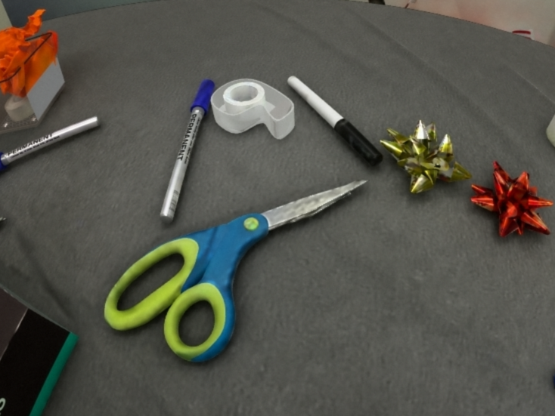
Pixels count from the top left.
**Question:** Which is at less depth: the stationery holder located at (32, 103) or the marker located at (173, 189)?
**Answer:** marker

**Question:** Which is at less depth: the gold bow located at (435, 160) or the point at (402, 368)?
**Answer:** point at (402, 368)

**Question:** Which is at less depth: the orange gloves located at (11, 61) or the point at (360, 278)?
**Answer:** point at (360, 278)

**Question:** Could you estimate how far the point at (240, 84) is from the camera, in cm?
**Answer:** 33.2

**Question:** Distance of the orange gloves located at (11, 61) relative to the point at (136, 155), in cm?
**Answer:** 17.7

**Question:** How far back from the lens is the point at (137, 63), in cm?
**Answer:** 41.9

